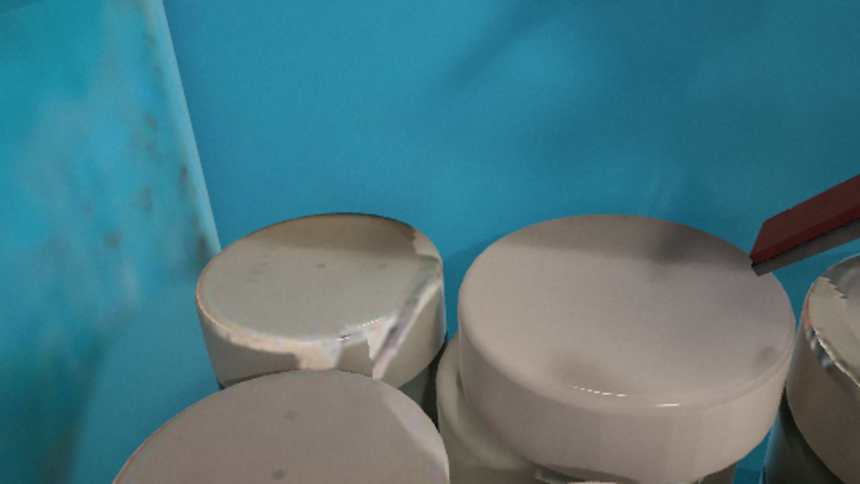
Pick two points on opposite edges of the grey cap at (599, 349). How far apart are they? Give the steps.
True size ≈ 10.6 cm
Edges: (459, 349), (792, 349)
Size in the image = 792 - 459 = 333 px
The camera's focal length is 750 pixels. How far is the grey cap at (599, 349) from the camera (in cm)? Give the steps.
Distance from the camera = focal length * true size / size in the image = 750 * 10.6 / 333 = 23.9 cm
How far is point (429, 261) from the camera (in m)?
0.30
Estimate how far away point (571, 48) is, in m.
0.29
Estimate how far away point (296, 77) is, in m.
0.32
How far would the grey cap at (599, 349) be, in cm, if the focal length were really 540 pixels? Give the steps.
Distance from the camera = focal length * true size / size in the image = 540 * 10.6 / 333 = 17.2 cm
